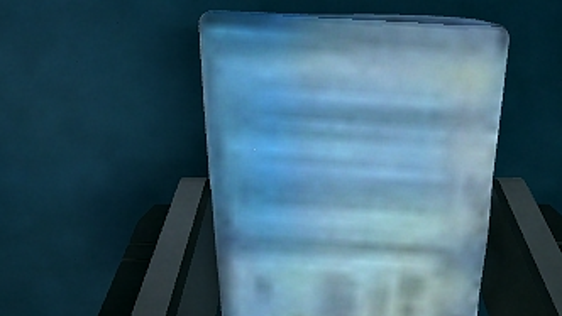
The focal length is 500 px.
Q: What's the depth to the flat pack at pixel (307,188)? A rough figure will do.
A: 10 centimeters
Q: Can you tell how far the point at (381,38) is from the camera? A rough figure will do.
A: 9 centimeters
Q: Find the distance between the point at (422,271) and the camera. A rough figure will do.
A: 10 centimeters
Q: Report the depth value at the point at (210,22). A rough figure will do.
A: 9 centimeters
Q: Quick check: how far is the point at (261,315) from the point at (225,68)? A rough figure will do.
A: 5 centimeters
